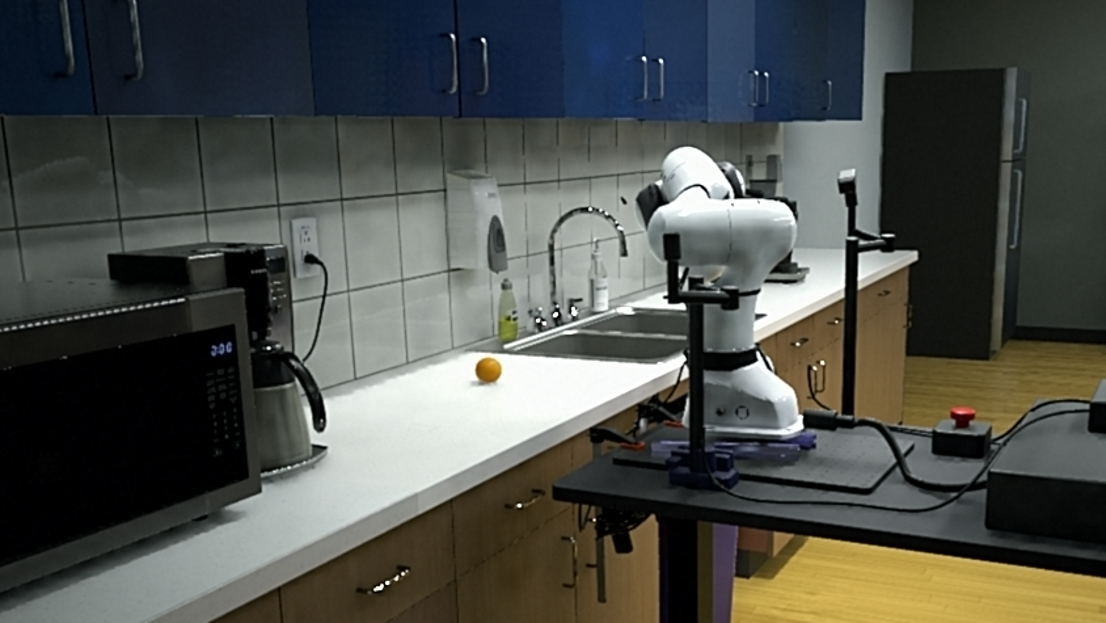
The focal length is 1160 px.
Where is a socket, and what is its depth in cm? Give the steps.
Location: (299, 243)
Opposite edges: (302, 217), (306, 276)
Size in the image = √((306 − 302)² + (276 − 217)²) = 59 px
Actual size ≈ 12.2 cm
Depth = focal length × actual size ÷ size in the image = 1160 × 12.2 ÷ 59 = 239.9 cm
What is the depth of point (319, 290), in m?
2.493
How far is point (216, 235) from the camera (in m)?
2.213
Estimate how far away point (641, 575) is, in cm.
270.6
